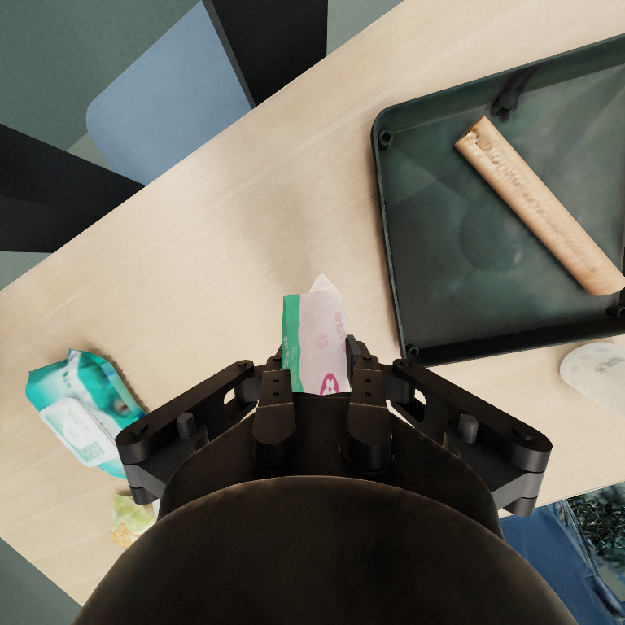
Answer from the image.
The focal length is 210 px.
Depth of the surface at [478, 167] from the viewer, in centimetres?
Roughly 21.6 cm.
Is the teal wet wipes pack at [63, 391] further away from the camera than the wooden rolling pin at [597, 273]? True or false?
True
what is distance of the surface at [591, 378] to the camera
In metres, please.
That's 0.246 m.
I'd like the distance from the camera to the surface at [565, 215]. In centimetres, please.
About 21.1 cm from the camera.
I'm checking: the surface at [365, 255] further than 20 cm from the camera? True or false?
True
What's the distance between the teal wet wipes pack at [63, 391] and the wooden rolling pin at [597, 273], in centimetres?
Close to 64.5 cm.
